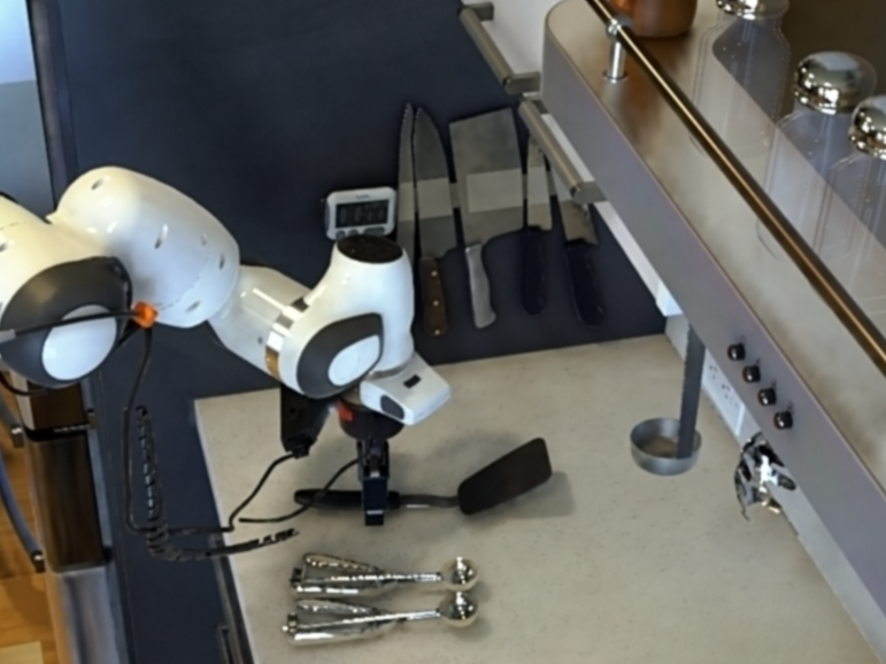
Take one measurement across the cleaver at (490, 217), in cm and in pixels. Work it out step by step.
Real span: about 7.6 cm
Edges: (462, 221), (522, 214)
Apparent span = sqrt((522 - 462)^2 + (221 - 214)^2) = 60 px
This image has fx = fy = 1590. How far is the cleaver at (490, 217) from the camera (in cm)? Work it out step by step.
Distance from the camera = focal length * real span / apparent span = 1590 * 7.6 / 60 = 201.4 cm
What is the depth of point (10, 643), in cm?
293.5
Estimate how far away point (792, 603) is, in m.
1.72
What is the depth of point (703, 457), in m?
1.91
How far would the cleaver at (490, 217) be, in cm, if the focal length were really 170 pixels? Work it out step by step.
Distance from the camera = focal length * real span / apparent span = 170 * 7.6 / 60 = 21.5 cm
